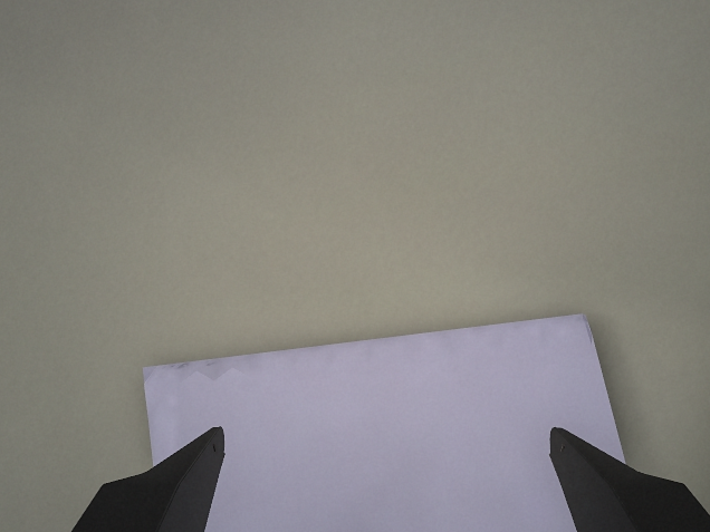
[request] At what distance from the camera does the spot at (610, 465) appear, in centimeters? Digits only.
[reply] 11.5
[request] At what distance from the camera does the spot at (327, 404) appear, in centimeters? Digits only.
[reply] 21.6
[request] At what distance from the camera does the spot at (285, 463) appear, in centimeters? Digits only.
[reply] 21.5
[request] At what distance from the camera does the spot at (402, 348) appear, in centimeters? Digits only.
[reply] 21.6
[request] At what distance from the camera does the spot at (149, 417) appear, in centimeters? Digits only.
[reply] 24.3
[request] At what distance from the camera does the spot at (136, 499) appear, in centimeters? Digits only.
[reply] 10.3
